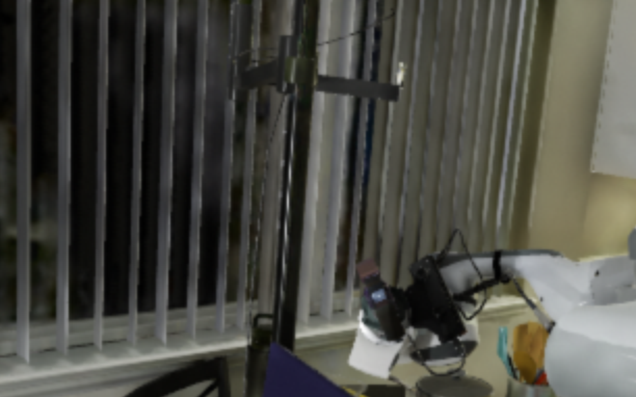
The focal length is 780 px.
The vertical blinds at pixel (449,96) appears at a camera distance of 7.9 feet.
Seen from the camera, the spot at pixel (408,42) lies at a depth of 7.7 feet.
From the lens, the spot at pixel (504,38) is about 8.3 feet away.
A string stretched from the spot at pixel (408,42) to the vertical blinds at pixel (449,96) would measure 0.7 feet.
The spot at pixel (420,171) appears at a camera distance of 7.9 feet.
